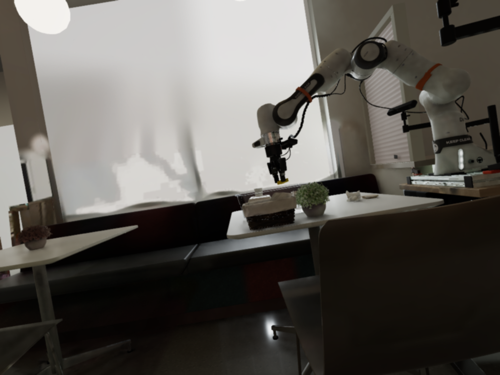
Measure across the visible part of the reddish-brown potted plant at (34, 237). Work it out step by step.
Physical span ≈ 12.8 cm
Edges: (32, 225), (36, 249)
Span in the image = √((36 − 32)² + (249 − 225)²) = 24 px
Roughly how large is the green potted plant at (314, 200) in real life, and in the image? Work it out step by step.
Physical span ≈ 12.3 cm
Edges: (297, 191), (326, 206)
Span in the image = √((326 − 297)² + (206 − 191)²) = 33 px
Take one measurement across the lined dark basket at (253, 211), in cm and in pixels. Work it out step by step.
Physical span ≈ 17.2 cm
Edges: (245, 217), (294, 208)
Span in the image = √((294 − 245)² + (217 − 208)²) = 50 px
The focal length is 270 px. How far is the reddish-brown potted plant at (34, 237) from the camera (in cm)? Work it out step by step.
Distance = focal length × physical span ÷ span in the image = 270 × 12.8 ÷ 24 = 144.0 cm
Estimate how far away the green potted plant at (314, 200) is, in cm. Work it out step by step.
Distance = focal length × physical span ÷ span in the image = 270 × 12.3 ÷ 33 = 100.6 cm
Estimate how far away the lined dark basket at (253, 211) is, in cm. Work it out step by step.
Distance = focal length × physical span ÷ span in the image = 270 × 17.2 ÷ 50 = 92.9 cm
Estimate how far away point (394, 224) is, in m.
0.47
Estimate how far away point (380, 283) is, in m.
0.50
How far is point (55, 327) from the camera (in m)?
1.40
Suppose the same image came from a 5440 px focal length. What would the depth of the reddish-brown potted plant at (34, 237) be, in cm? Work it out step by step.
Distance = focal length × physical span ÷ span in the image = 5440 × 12.8 ÷ 24 = 2901.3 cm
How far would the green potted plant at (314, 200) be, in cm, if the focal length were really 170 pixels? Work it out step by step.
Distance = focal length × physical span ÷ span in the image = 170 × 12.3 ÷ 33 = 63.4 cm
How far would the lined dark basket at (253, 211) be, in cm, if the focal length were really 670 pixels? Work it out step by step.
Distance = focal length × physical span ÷ span in the image = 670 × 17.2 ÷ 50 = 230.5 cm
